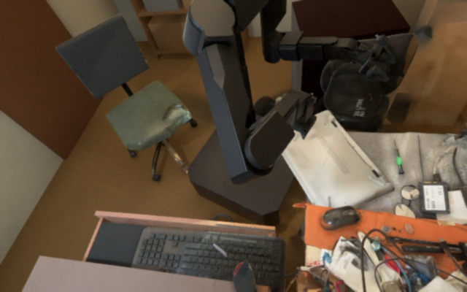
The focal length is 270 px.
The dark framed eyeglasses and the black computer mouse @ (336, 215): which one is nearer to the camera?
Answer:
The black computer mouse
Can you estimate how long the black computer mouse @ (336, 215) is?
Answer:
10.2 cm
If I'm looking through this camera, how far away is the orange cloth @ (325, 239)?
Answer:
69.6 cm
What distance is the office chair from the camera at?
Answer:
159.3 cm
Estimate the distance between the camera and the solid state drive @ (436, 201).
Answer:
79.3 cm
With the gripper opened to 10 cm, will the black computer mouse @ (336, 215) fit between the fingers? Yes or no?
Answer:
Yes
